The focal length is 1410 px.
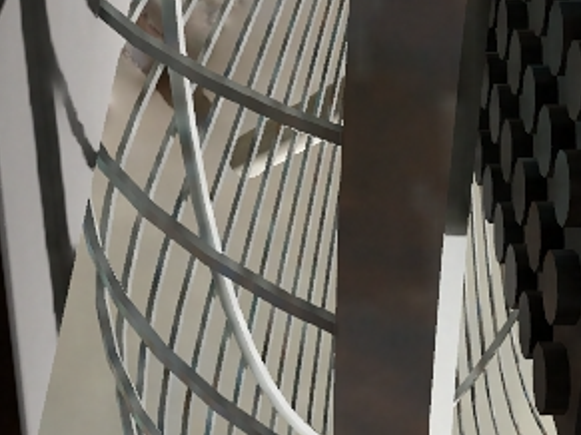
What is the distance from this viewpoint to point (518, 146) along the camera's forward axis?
0.225 feet

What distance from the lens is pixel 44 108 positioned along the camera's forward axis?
0.064 m

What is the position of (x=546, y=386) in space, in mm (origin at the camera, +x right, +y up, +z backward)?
(11, -7, -60)

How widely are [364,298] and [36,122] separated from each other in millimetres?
20

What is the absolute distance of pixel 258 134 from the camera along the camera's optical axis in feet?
0.599

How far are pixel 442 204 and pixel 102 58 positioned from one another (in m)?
0.029

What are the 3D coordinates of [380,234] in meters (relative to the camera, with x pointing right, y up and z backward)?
(0.004, -0.001, -0.069)

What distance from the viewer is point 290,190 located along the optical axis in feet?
2.515

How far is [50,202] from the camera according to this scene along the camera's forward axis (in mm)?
66

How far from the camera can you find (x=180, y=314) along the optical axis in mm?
155

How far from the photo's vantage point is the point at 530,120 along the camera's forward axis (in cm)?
6.4

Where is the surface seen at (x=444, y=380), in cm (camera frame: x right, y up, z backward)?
(0.8, -0.9, -7.5)

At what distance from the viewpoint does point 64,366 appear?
2.190 ft

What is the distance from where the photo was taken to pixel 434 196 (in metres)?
0.067

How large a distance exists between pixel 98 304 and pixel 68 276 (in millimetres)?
44
